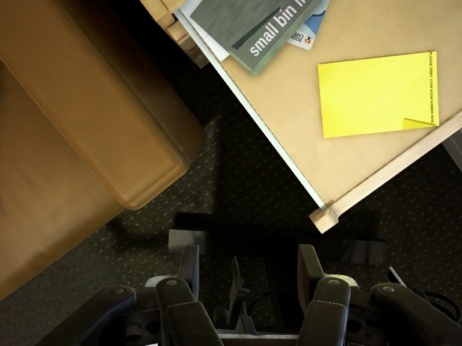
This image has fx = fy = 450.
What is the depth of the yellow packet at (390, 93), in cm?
56.4
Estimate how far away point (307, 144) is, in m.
0.579
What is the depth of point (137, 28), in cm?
122.8
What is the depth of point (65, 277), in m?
1.353
